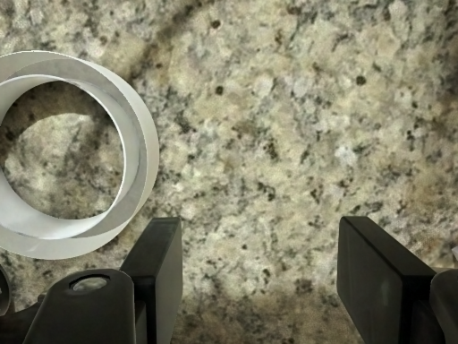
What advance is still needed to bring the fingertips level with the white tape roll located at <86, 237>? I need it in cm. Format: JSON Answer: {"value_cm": 8.1}
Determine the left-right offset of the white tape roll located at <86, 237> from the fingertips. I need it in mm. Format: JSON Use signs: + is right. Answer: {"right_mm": -77}
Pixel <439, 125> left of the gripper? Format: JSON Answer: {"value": false}
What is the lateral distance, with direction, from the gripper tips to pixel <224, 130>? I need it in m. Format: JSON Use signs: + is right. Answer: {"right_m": -0.010}
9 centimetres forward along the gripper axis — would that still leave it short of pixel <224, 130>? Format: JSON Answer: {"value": true}
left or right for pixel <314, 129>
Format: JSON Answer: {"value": "right"}
